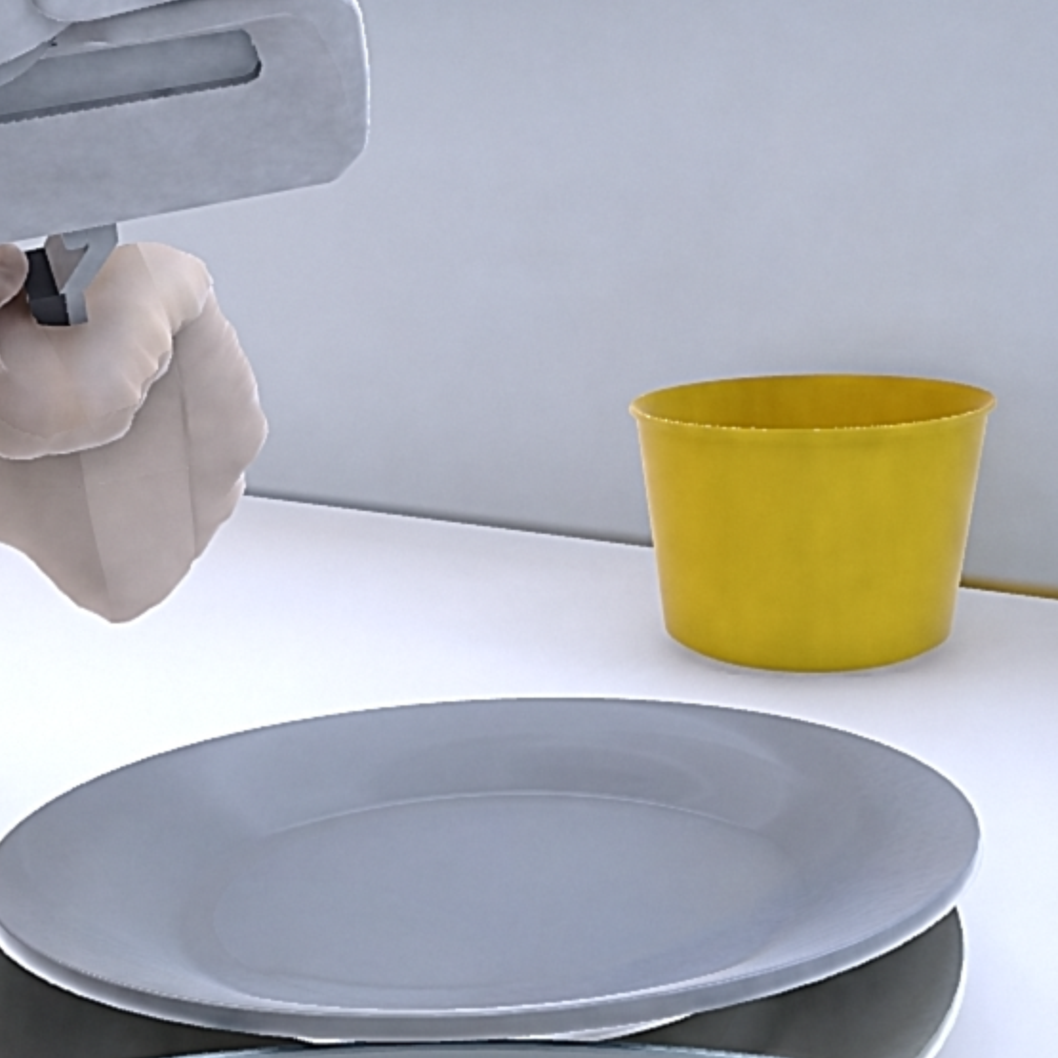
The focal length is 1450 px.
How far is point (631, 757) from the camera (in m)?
0.41
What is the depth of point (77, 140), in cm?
33.6
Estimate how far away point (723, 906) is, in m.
0.32
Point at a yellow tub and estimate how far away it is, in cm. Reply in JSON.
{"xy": [761, 574], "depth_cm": 53.7}
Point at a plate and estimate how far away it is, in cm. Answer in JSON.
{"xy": [603, 910], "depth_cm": 32.4}
